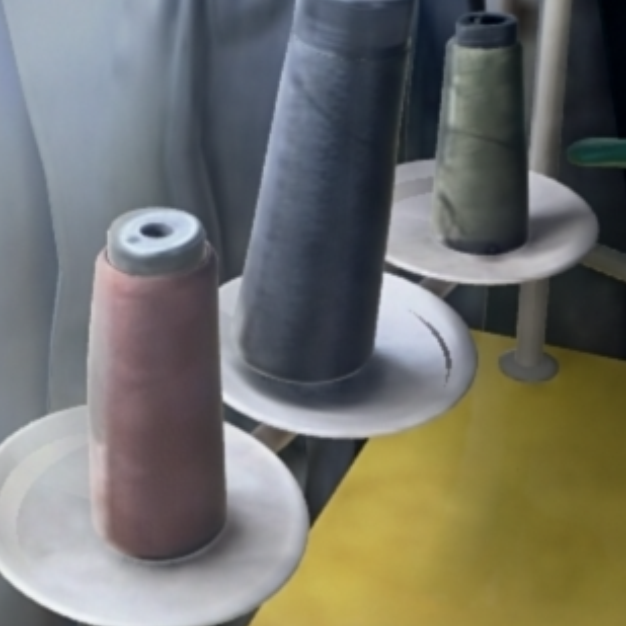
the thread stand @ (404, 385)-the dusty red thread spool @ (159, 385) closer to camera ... The dusty red thread spool
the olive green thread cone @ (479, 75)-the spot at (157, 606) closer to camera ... The spot at (157, 606)
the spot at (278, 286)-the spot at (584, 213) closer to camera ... The spot at (278, 286)
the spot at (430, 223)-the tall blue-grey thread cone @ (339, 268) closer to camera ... The tall blue-grey thread cone @ (339, 268)
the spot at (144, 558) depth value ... 51.1 centimeters
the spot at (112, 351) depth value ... 47.5 centimeters
